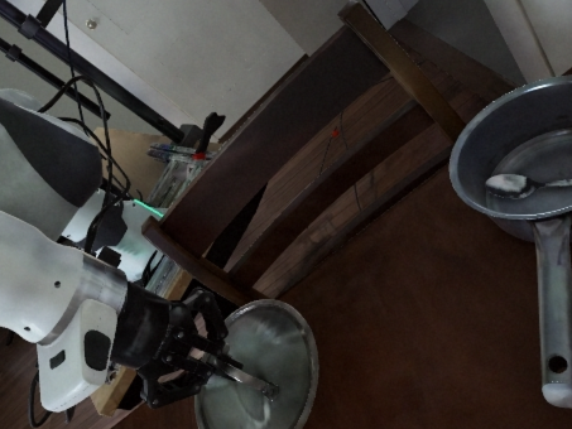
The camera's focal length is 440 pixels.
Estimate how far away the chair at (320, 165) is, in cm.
59.7
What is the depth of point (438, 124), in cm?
58.4
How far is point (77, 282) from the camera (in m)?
0.366
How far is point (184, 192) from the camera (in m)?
0.648
